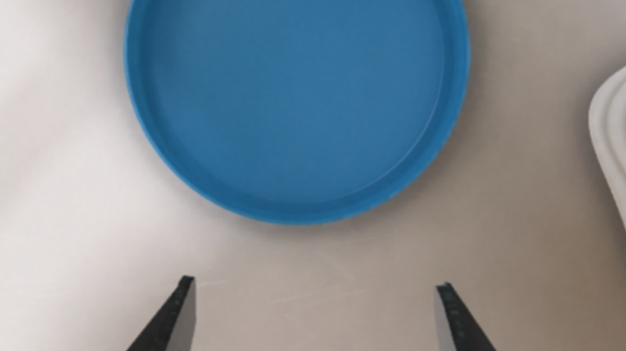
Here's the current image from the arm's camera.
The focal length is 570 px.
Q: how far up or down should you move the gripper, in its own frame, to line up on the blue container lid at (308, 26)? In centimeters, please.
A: The TCP, moving up or down in the gripper's frame to center on the blue container lid at (308, 26), needs to go 2.2 centimeters up.
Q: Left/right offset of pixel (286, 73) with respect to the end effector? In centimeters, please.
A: To line the gripper up with pixel (286, 73), it needs to move 1.5 centimeters to the left.
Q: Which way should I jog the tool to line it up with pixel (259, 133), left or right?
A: In the photo, pixel (259, 133) is found to the left of the gripper.
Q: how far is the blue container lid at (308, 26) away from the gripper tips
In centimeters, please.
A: The distance separating the blue container lid at (308, 26) from the fingertips is 12.5 centimeters.
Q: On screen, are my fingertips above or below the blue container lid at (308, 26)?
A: The fingertips appear below the blue container lid at (308, 26) in the photo.
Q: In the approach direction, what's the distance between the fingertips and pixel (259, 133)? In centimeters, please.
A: The fingertips would come level with pixel (259, 133) after a forward move of 10.0 centimeters.
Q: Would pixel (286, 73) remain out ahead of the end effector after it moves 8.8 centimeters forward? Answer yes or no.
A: yes
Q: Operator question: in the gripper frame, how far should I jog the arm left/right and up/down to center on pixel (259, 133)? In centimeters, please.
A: The in-plane displacement from the gripper axis to pixel (259, 133) amounts to 2.6 centimeters to the left and 1.5 centimeters down.
